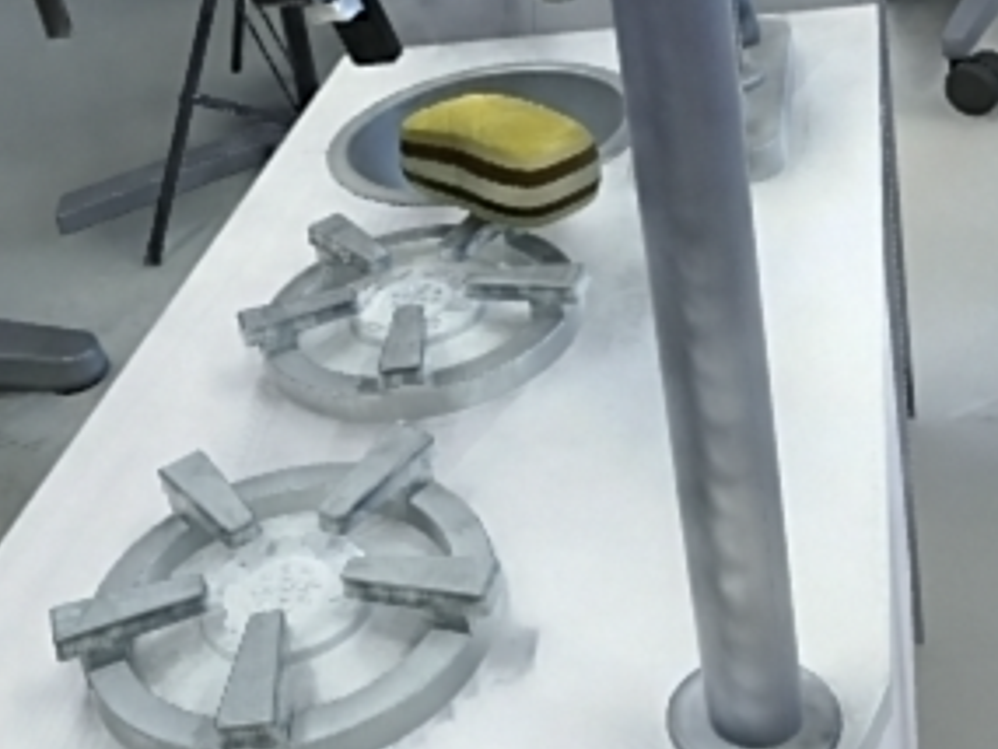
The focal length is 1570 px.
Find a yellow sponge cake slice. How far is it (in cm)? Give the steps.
Pixel: (541, 176)
Edges: (403, 126), (598, 191)
Apparent size = √((598 - 403)² + (191 - 126)²) = 206 px
True size ≈ 8.7 cm
Depth = focal length · true size / apparent size = 1570 · 8.7 / 206 = 66.3 cm
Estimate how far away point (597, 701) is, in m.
0.436
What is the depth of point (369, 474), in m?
0.511
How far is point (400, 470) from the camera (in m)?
0.513
